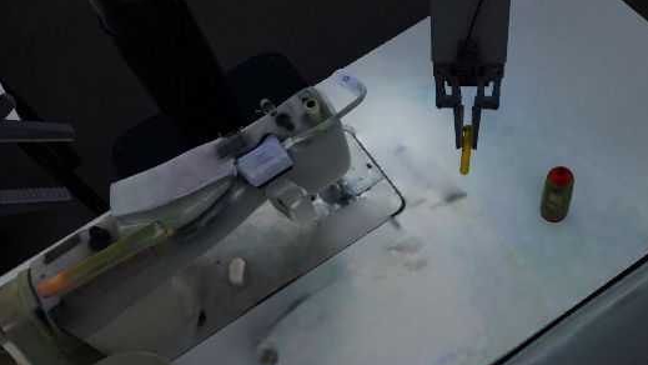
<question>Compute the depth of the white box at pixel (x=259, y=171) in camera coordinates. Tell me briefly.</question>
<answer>816mm.</answer>
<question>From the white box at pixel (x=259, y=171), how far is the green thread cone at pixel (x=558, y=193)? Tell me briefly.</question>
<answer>Around 391mm.</answer>
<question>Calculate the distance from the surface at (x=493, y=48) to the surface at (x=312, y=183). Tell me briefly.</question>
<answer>approx 294mm</answer>
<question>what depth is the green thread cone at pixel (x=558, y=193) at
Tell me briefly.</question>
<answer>Approximately 888mm.</answer>
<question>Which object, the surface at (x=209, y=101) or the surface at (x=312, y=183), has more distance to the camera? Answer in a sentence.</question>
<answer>The surface at (x=209, y=101) lies farther out.</answer>
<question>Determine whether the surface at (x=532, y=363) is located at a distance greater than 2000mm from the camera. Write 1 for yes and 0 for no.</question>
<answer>0</answer>
